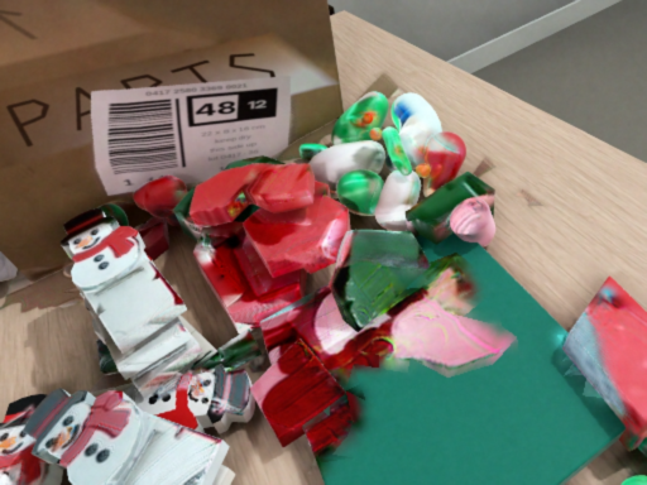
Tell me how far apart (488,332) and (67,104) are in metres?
0.224

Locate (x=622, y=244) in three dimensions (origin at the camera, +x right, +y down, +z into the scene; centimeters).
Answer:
(14.8, 0.1, 25.7)

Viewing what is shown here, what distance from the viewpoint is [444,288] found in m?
0.240

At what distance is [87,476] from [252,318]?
0.309 feet

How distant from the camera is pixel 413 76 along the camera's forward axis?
395 mm

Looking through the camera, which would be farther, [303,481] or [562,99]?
[562,99]

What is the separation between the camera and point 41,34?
23.0 cm

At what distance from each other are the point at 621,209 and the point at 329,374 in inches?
7.06

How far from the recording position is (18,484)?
203 millimetres

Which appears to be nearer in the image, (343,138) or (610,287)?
(610,287)

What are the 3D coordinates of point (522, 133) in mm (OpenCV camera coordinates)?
(126, -69, 328)

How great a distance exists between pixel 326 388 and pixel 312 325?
34mm

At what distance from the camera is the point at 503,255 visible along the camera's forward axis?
26.3cm

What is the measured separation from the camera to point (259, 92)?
0.316m

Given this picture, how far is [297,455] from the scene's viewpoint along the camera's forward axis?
0.208 meters

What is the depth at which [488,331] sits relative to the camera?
0.726 feet

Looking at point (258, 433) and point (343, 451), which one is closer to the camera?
point (343, 451)
